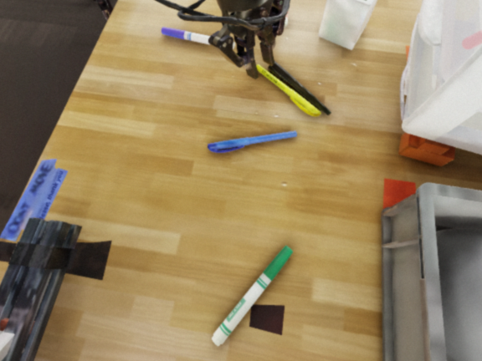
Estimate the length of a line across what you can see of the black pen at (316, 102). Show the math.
Actual size ≈ 8.4 cm
Edge pixels: (292, 81), (330, 114)
Size in the image = √((330 − 292)² + (114 − 81)²) = 50 px
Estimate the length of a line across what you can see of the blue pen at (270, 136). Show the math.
Actual size ≈ 7.3 cm
Edge pixels: (249, 140), (296, 133)
Size in the image = √((296 − 249)² + (140 − 133)²) = 48 px
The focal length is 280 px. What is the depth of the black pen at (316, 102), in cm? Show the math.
Distance = focal length × actual size / size in the image = 280 × 8.4 / 50 = 47.0 cm
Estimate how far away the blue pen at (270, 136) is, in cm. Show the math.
Distance = focal length × actual size / size in the image = 280 × 7.3 / 48 = 42.6 cm
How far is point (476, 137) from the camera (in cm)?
35.0
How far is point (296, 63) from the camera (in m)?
0.497
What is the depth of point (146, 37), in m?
0.525
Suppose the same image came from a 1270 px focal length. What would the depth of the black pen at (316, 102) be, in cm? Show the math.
Distance = focal length × actual size / size in the image = 1270 × 8.4 / 50 = 213.4 cm
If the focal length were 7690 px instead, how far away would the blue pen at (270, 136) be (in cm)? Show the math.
Distance = focal length × actual size / size in the image = 7690 × 7.3 / 48 = 1169.5 cm
